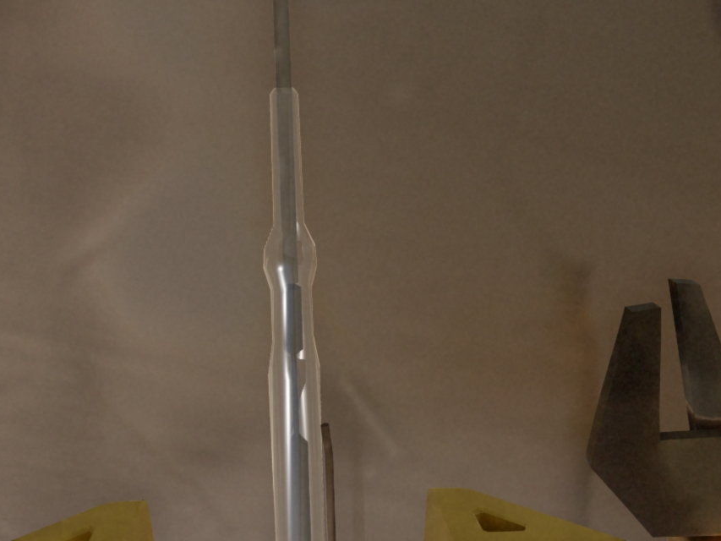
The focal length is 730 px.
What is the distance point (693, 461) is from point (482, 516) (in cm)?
6.6

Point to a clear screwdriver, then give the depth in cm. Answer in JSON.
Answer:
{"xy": [294, 496], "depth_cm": 12.9}

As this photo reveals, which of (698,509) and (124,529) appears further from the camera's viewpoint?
(698,509)

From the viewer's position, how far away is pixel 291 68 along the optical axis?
11.6cm

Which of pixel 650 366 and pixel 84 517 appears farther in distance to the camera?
pixel 650 366

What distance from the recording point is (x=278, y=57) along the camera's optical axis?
0.376ft

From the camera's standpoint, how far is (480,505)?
0.09 meters

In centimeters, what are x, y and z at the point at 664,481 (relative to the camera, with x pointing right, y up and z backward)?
(5.4, -3.8, -13.2)

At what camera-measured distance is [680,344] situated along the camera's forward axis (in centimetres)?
13.4

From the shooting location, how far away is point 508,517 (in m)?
0.08

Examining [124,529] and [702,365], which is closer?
[124,529]

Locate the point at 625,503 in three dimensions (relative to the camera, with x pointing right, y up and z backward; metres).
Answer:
(0.048, -0.042, -0.134)

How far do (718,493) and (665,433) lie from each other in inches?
0.56

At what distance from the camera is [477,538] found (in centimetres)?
7.7

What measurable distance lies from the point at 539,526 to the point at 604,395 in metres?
0.06

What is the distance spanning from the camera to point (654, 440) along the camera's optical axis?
13.1 cm

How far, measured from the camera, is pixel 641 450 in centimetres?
13.0
